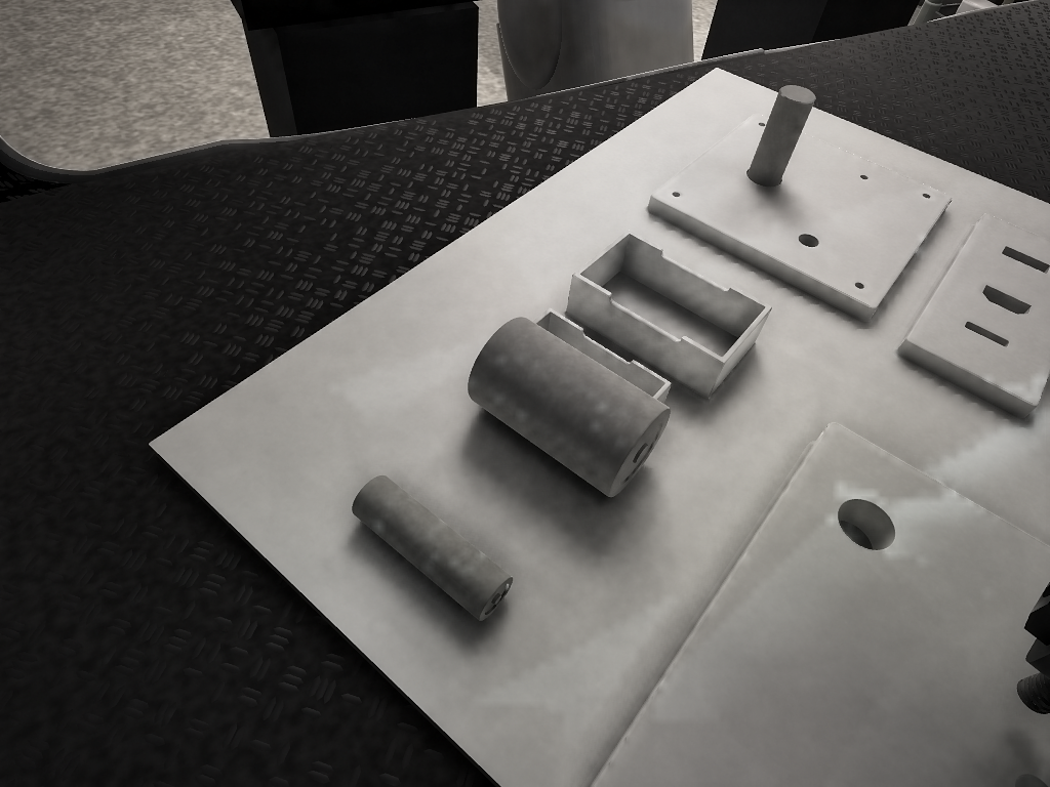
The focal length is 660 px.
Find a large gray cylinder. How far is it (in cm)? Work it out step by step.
Position in the image: (593, 403)
Edge pixels: (485, 344), (647, 457)
Size in pixels = √((647 − 485)² + (457 − 344)²) = 198 px
True size ≈ 6.2 cm
Depth = focal length × true size ÷ size in pixels = 660 × 6.2 ÷ 198 = 20.7 cm
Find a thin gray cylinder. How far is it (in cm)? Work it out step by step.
Position in the image: (426, 553)
Edge pixels: (363, 486), (500, 602)
Size in pixels = √((500 − 363)² + (602 − 486)²) = 180 px
True size ≈ 5.2 cm
Depth = focal length × true size ÷ size in pixels = 660 × 5.2 ÷ 180 = 19.1 cm
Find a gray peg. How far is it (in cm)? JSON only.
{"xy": [770, 157], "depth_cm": 30.9}
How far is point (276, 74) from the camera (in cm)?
46.3
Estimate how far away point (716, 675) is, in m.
0.17
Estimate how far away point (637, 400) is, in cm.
19.7
